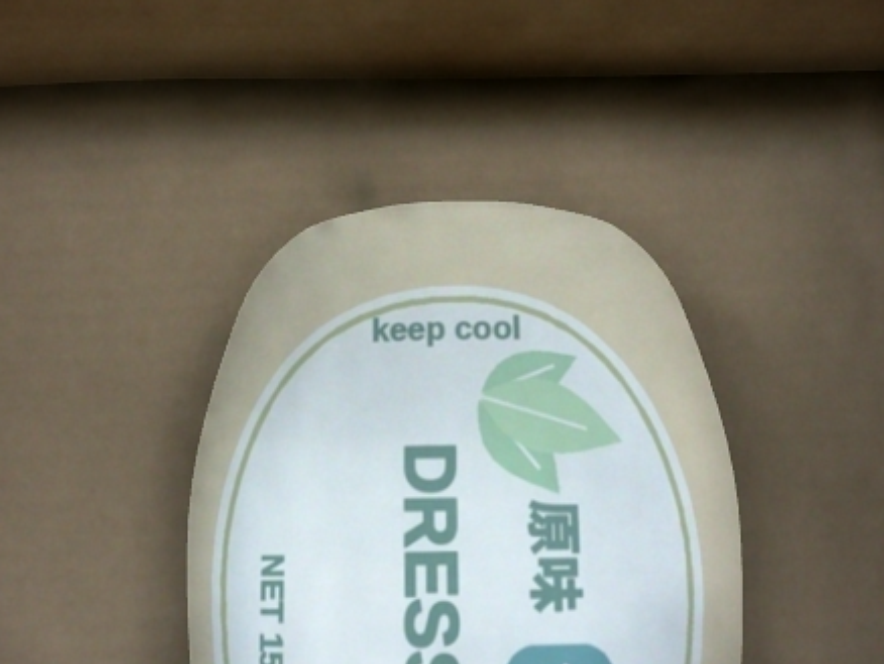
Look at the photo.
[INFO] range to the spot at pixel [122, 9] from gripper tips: 111 mm
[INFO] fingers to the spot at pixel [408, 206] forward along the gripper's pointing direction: 54 mm
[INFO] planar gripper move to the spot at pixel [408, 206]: 9 mm left and 26 mm up
